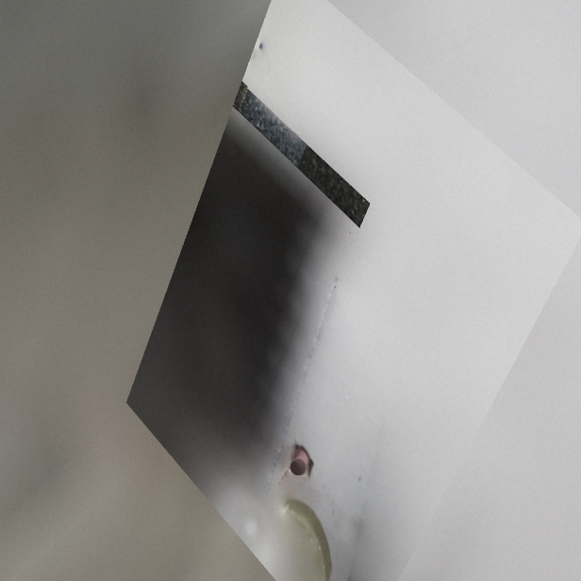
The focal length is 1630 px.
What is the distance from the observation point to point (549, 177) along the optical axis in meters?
3.347

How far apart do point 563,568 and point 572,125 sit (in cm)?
95.2

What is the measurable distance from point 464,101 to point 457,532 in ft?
3.224

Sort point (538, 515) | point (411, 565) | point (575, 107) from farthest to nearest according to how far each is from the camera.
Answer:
point (411, 565) > point (538, 515) > point (575, 107)

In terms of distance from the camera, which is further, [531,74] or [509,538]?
[509,538]

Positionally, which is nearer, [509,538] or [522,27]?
[522,27]

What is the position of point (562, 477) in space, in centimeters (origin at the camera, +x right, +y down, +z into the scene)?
(57.8, 39.7, 345.4)

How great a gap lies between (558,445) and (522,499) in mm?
175

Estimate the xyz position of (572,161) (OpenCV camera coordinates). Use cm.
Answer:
(57.2, -26.0, 329.6)

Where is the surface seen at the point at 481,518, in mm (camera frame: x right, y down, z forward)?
(428, 511, 3648)

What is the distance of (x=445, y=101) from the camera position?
3.522 metres

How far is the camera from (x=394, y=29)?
3.598 meters

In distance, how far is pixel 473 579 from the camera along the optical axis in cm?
369.8

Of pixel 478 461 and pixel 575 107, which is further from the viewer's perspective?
pixel 478 461

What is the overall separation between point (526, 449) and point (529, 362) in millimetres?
195

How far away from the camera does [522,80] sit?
335.6 centimetres

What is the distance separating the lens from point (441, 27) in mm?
3495

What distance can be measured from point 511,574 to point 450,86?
3.560ft

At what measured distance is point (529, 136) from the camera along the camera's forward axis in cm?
336.8

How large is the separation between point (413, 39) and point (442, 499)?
104.4cm

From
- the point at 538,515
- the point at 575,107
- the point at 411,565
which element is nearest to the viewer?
the point at 575,107

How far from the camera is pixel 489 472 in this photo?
11.838 ft

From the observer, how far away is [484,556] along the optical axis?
12.012 ft
